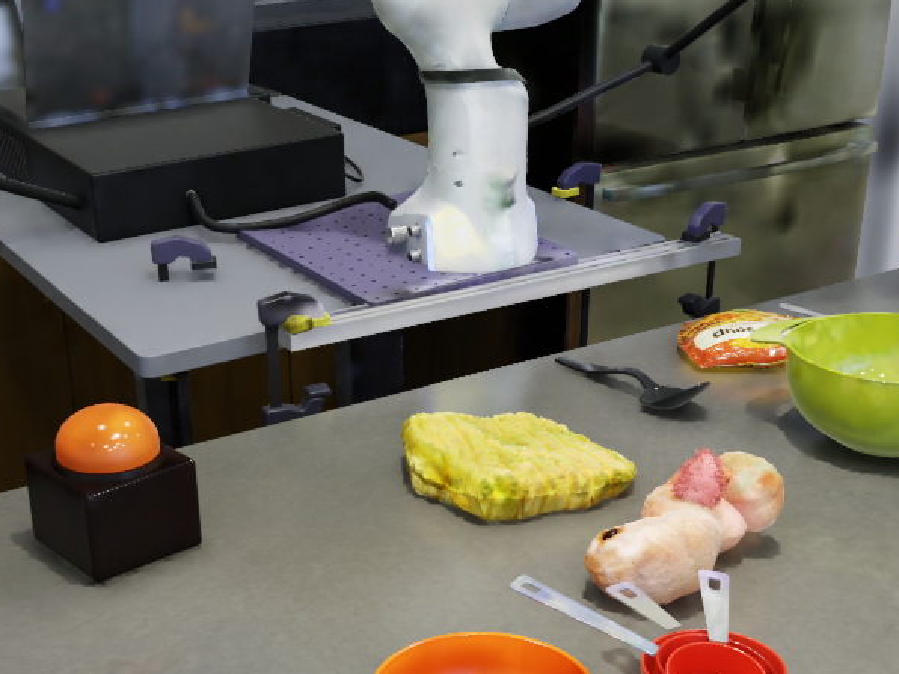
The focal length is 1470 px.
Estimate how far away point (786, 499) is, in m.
1.24
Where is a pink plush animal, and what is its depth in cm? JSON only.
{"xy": [681, 534], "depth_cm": 104.8}
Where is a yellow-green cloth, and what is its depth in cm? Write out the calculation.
Pixel: (548, 474)
Opposite edges: (405, 466), (634, 466)
Span in the image = 634 - 405 = 229 px
Real span ≈ 19.5 cm
Distance = focal length × real span / span in the image = 1470 × 19.5 / 229 = 125.2 cm
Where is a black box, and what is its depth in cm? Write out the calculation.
Pixel: (112, 468)
Opposite edges: (31, 518), (189, 458)
Span in the image = √((189 - 31)² + (518 - 458)²) = 169 px
Real span ≈ 14.2 cm
Distance = focal length × real span / span in the image = 1470 × 14.2 / 169 = 123.5 cm
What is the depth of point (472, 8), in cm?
151.9
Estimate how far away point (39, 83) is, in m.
2.02
